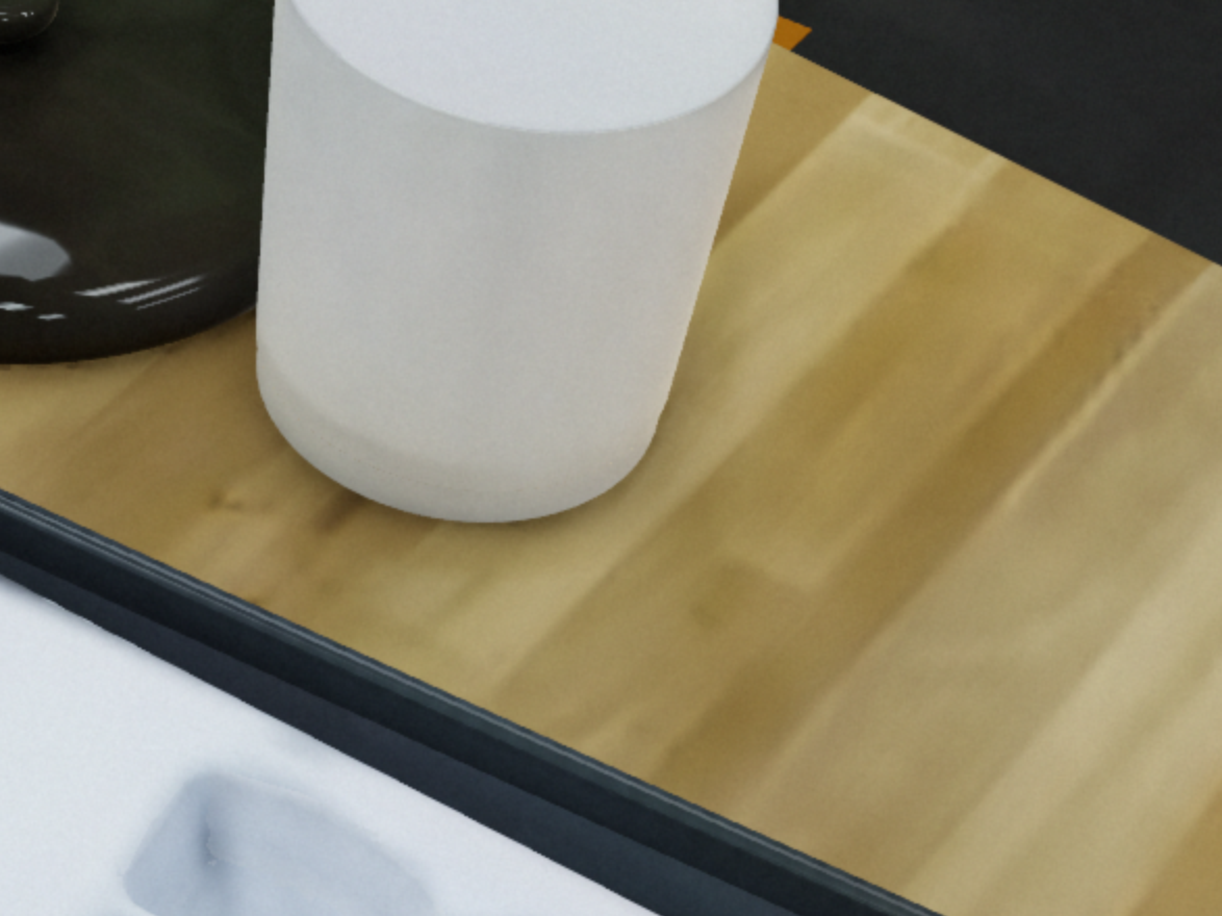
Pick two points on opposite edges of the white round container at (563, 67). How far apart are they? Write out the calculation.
True size ≈ 6.8 cm
Edges: (264, 187), (722, 214)
Apparent size = √((722 − 264)² + (214 − 187)²) = 459 px
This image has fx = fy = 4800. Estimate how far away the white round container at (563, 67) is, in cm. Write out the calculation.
Distance = focal length × true size / apparent size = 4800 × 6.8 / 459 = 71.1 cm
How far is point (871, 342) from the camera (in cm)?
77.7
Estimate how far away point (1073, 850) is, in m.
0.70
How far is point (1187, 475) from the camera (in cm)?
76.5
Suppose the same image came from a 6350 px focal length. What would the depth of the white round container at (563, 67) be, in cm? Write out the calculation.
Distance = focal length × true size / apparent size = 6350 × 6.8 / 459 = 94.1 cm
